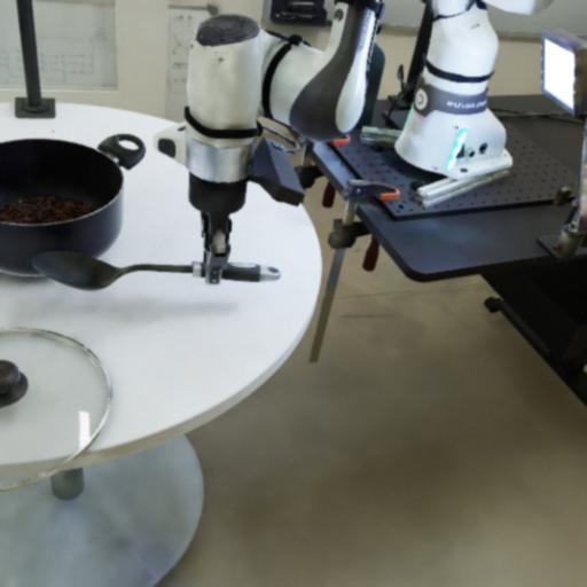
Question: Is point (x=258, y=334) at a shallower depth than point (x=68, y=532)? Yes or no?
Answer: yes

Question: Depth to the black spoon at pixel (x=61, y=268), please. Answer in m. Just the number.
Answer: 0.93

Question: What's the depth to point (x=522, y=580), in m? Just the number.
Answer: 1.54

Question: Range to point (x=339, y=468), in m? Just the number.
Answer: 1.70

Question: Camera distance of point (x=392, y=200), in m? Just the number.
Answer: 1.18

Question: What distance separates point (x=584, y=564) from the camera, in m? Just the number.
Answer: 1.59

